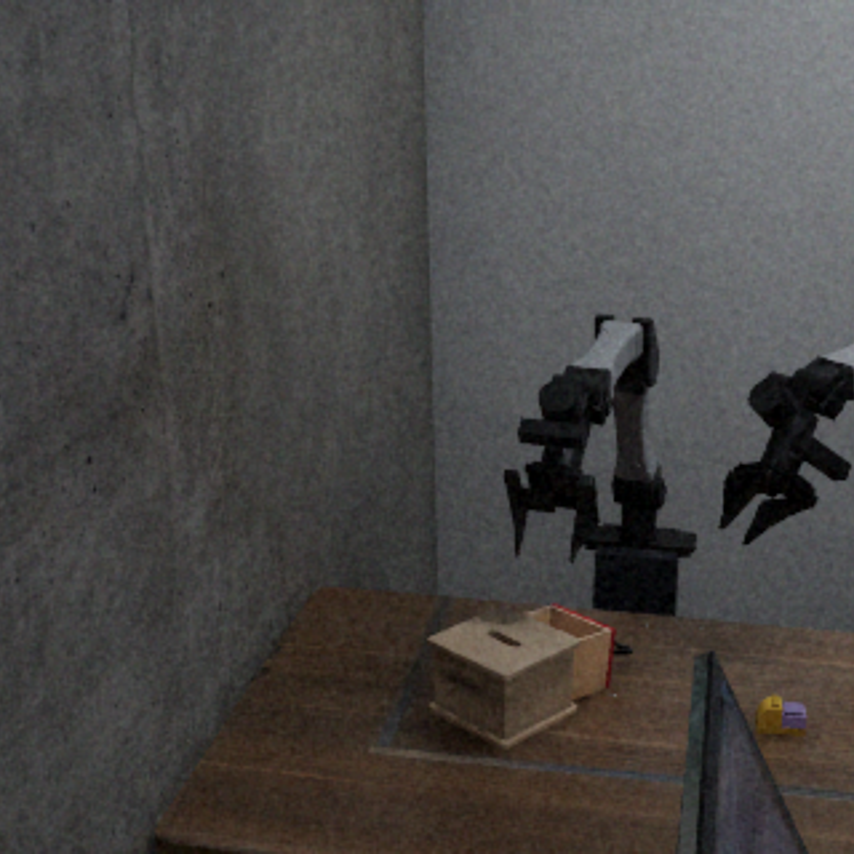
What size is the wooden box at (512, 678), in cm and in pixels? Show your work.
True size ≈ 18.9 cm
Edges: (435, 672), (573, 683)
Size in the image = √((573 - 435)² + (683 - 672)²) = 138 px
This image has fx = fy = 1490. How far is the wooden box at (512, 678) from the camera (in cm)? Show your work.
Depth = focal length · true size / size in the image = 1490 · 18.9 / 138 = 204.1 cm
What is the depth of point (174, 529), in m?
1.852
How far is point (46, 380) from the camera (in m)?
1.507
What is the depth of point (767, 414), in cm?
215.0
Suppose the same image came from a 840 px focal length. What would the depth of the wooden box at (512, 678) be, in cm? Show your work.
Depth = focal length · true size / size in the image = 840 · 18.9 / 138 = 115.0 cm
